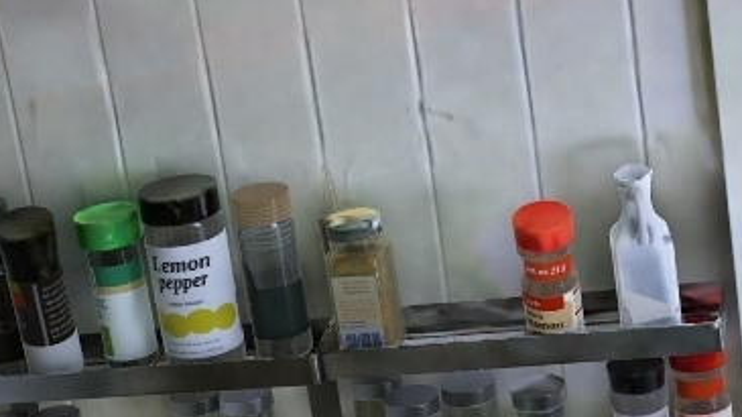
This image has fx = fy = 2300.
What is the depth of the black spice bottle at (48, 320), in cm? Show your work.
Actual size: about 4.5 cm
Opposite edges: (18, 328), (72, 315)
Size in the image = sqrt((72 - 18)^2 + (328 - 315)^2) = 56 px
Depth = focal length * actual size / size in the image = 2300 * 4.5 / 56 = 184.8 cm
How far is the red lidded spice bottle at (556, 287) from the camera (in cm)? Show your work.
Actual size: about 4.3 cm
Opposite edges: (522, 291), (579, 285)
Size in the image = sqrt((579 - 522)^2 + (291 - 285)^2) = 57 px
Depth = focal length * actual size / size in the image = 2300 * 4.3 / 57 = 173.5 cm
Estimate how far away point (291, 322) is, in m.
1.842
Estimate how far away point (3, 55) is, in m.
1.872
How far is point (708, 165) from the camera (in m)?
1.768
